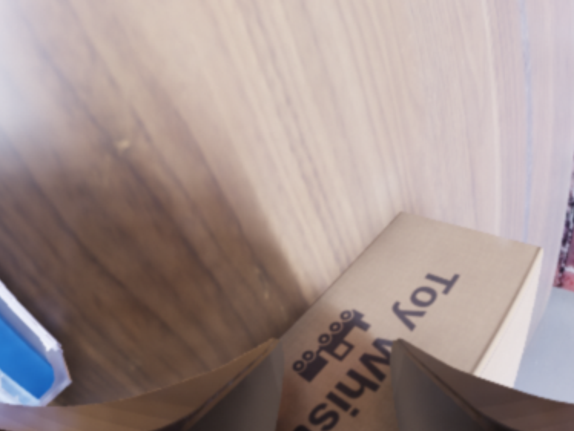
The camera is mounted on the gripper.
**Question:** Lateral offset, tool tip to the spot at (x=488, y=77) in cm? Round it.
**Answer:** right 9

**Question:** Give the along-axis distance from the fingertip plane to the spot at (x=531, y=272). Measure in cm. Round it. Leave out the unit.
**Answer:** 2

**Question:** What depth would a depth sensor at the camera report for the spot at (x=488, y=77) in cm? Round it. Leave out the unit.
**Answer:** 21

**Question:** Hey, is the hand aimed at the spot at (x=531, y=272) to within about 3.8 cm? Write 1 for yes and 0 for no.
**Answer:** 0

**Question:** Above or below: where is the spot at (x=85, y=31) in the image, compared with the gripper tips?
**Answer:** above

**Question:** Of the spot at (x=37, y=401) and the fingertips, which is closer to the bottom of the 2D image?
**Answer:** the spot at (x=37, y=401)

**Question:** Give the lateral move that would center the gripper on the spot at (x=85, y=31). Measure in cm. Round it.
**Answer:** left 6

